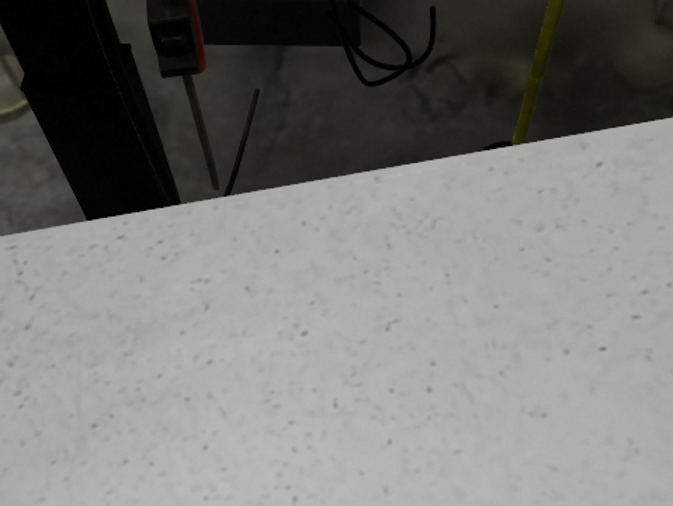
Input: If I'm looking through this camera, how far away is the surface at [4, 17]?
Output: 655 mm.
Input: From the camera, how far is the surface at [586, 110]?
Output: 1500 mm.
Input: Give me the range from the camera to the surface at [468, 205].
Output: 368 mm.
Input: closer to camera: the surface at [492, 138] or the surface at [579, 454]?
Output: The surface at [579, 454].
